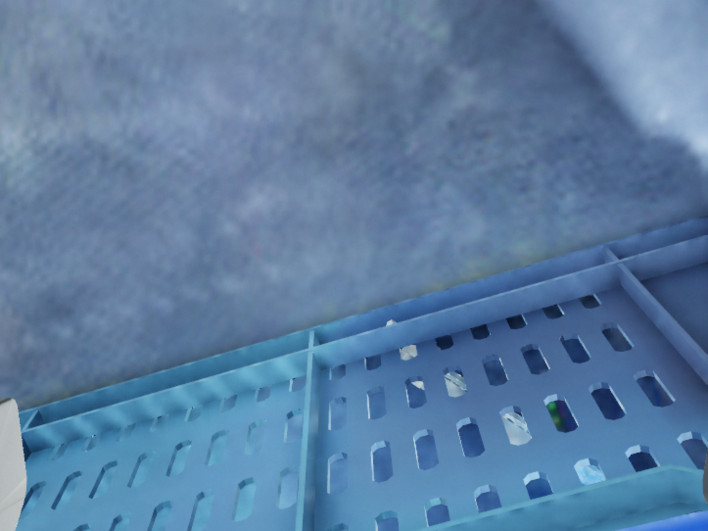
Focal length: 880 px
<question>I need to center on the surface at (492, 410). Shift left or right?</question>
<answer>Pretty sure it's right.</answer>
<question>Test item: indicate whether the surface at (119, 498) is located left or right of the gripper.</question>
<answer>left</answer>
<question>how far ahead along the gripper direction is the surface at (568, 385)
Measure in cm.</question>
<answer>It's 22.9 centimeters.</answer>
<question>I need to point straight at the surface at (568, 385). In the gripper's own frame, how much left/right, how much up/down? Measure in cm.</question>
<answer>The alignment correction needed for the surface at (568, 385) in gripper coordinates is 9.6 centimeters to the right and 12.3 centimeters down.</answer>
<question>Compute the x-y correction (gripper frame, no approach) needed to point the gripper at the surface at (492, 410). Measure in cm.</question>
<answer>It's 6.3 centimeters to the right and 13.3 centimeters down.</answer>
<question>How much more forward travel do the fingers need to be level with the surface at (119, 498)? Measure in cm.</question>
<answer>Something like 23.8 centimeters.</answer>
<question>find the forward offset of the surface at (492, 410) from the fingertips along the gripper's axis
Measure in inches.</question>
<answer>That'd be 8.9 inches.</answer>
